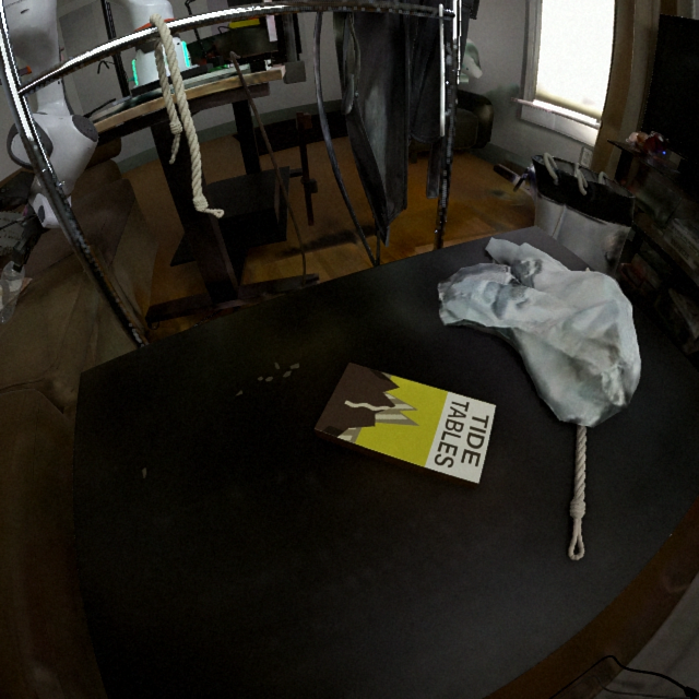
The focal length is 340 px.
Which has the larger depth value, the book at (431, 435) or the clothes rack at (131, 328)?
The clothes rack
Where along the depth axis is the short white rope at (579, 495), counting from the camera (cm)?
27.3 centimetres
Give me the range from the camera to the surface at (423, 447). (Unit: cm)
32.0 centimetres
Now determine: the surface at (436, 671) or the white cloth at (577, 369), which is farther from the camera?
The white cloth at (577, 369)
Tell me the distance from the viewpoint to the surface at (135, 71). (Unit: cm)
55.8 centimetres
For this image, determine the depth of the surface at (394, 330). (Unit: cm)
44.7 centimetres
